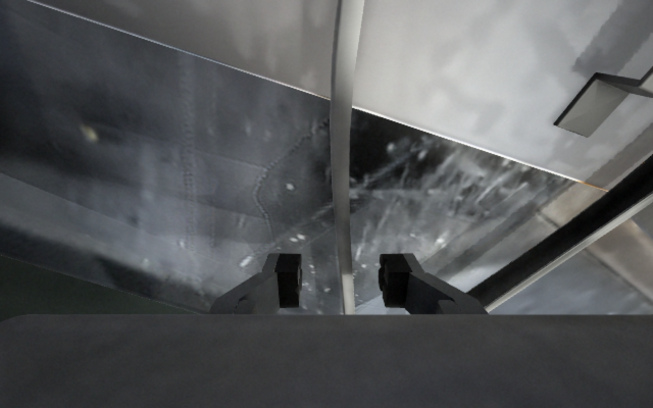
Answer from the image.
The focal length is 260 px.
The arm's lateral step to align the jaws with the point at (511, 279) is 9.1 cm right.
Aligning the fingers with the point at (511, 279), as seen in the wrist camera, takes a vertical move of 1.5 cm down.
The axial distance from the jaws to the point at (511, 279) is 0.8 cm.
